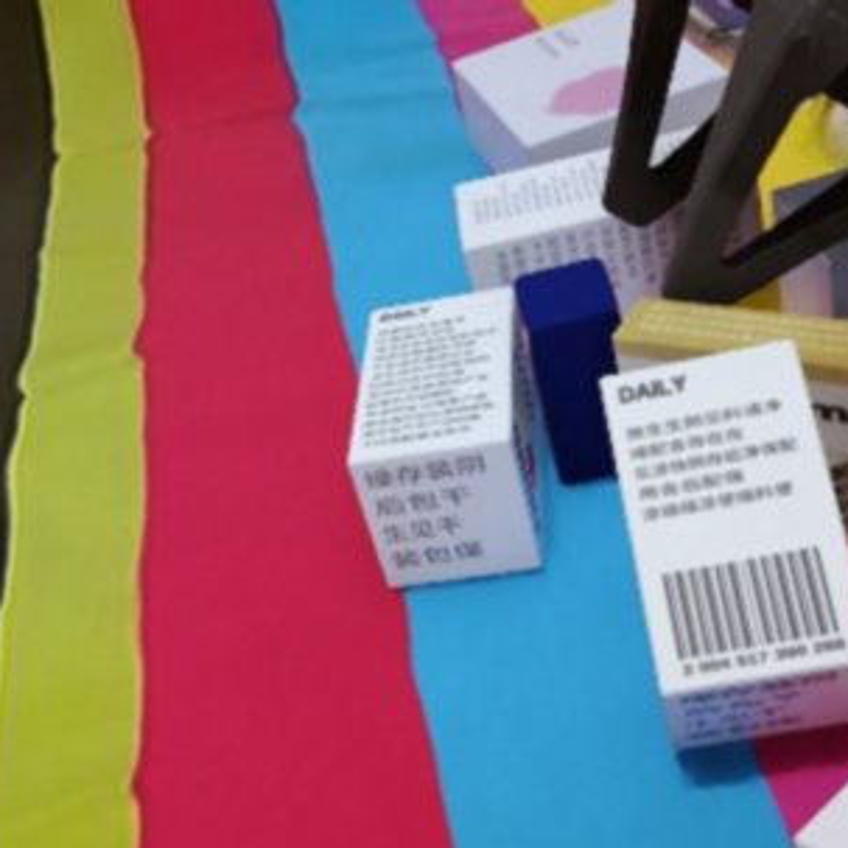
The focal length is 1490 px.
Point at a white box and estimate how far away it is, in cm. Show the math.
Location: (709, 544)
Edges: (705, 355), (780, 733)
Size in pixels = √((780 − 705)² + (733 − 355)²) = 385 px
Physical size ≈ 7.8 cm
Distance = focal length × physical size ÷ size in pixels = 1490 × 7.8 ÷ 385 = 30.2 cm
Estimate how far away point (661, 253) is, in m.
0.429
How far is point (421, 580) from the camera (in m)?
0.373
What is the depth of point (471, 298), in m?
0.396
